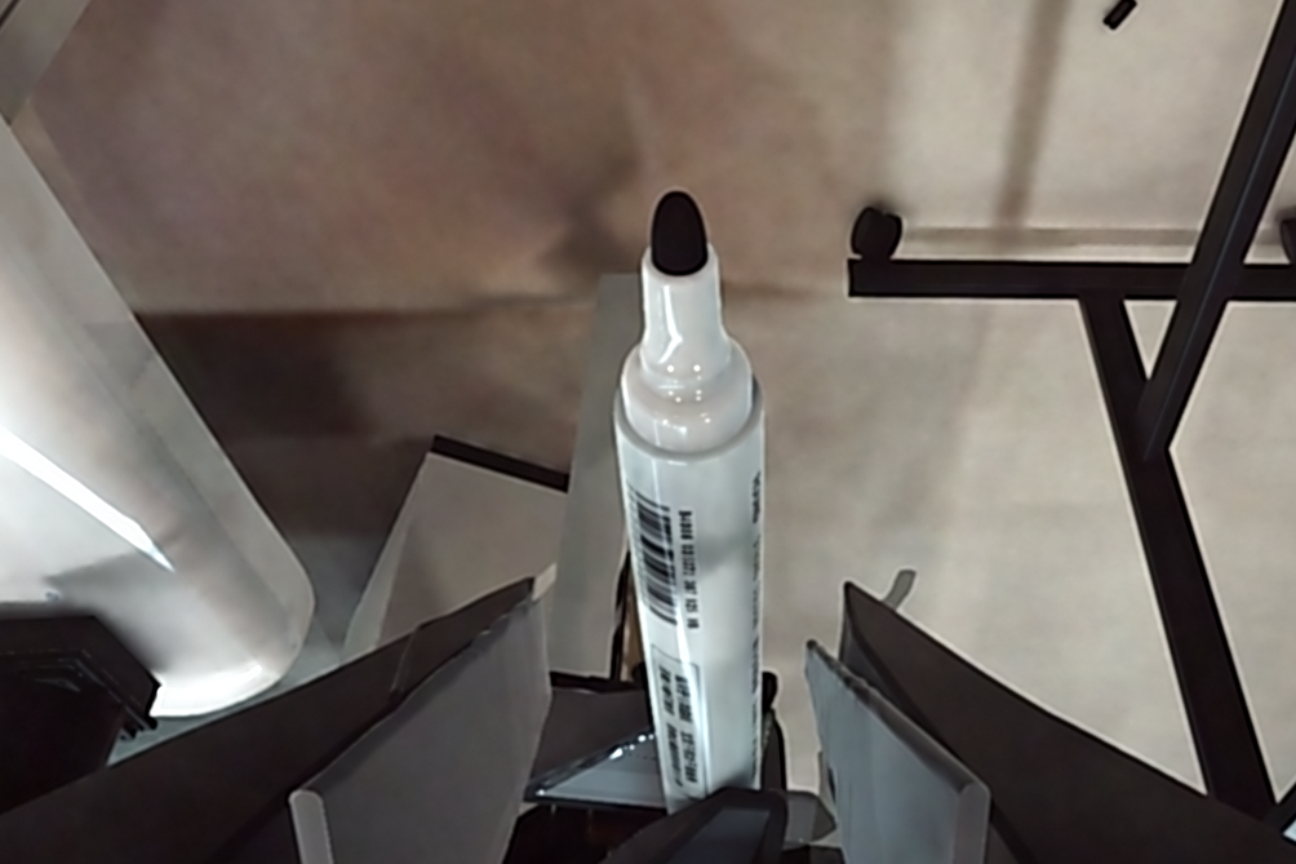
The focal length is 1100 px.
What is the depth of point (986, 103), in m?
1.11
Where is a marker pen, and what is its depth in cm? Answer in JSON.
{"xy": [679, 419], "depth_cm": 10.2}
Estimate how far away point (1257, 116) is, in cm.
75.7
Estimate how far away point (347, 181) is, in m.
1.18
